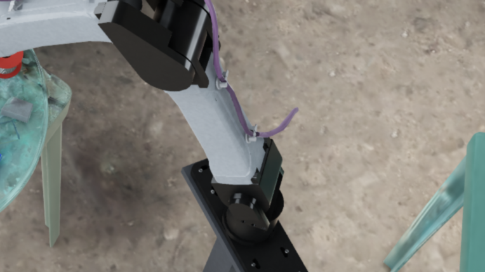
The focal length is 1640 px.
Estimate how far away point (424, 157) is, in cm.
272.2
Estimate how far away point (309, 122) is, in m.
2.719
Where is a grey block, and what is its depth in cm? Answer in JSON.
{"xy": [14, 105], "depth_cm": 209.4}
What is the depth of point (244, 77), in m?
2.740
